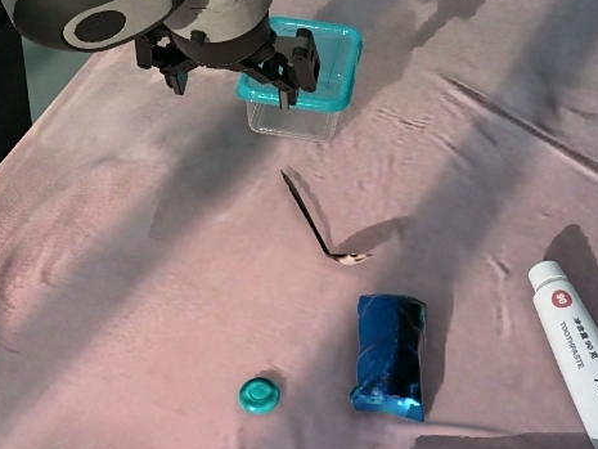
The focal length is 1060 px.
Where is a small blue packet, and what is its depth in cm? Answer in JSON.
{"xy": [391, 371], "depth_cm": 77.6}
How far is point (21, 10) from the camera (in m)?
0.627
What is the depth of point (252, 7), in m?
0.723
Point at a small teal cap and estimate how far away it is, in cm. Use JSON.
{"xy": [251, 395], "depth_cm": 78.7}
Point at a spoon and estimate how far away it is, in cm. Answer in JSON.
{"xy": [347, 260], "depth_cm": 87.4}
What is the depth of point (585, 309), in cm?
84.0
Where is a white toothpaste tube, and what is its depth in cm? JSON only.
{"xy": [581, 344], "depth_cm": 81.4}
